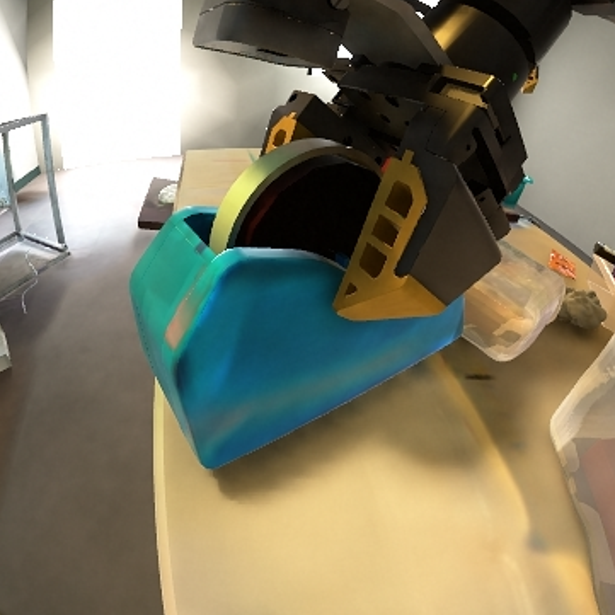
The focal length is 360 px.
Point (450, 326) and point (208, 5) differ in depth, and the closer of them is point (208, 5).
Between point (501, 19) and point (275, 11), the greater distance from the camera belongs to point (501, 19).
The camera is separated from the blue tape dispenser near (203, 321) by 0.11 m.
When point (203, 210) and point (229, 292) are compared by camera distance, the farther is point (203, 210).
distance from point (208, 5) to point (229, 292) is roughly 0.10 m
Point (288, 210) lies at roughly 0.12 m from the camera.
